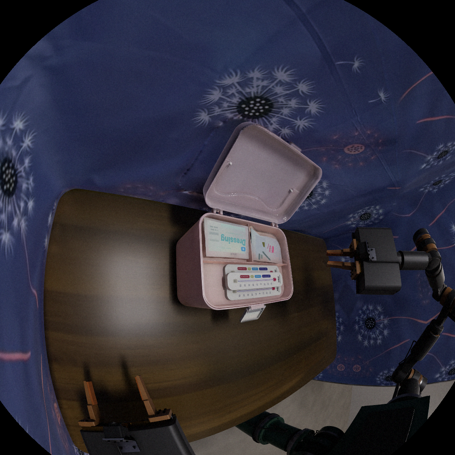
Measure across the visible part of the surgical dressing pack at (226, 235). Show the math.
Actual span: about 6.4 cm
Edges: (225, 257), (227, 222)
Span in pixels = sqrt((227 - 225)^2 + (257 - 222)^2) = 35 px
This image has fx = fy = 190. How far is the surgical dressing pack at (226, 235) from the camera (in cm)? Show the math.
Distance = focal length * actual span / span in pixels = 190 * 6.4 / 35 = 34.7 cm
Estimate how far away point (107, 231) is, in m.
0.333
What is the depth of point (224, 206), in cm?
34.1
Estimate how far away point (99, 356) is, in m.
0.252
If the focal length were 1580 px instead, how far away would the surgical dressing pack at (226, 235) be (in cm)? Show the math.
Distance = focal length * actual span / span in pixels = 1580 * 6.4 / 35 = 288.9 cm
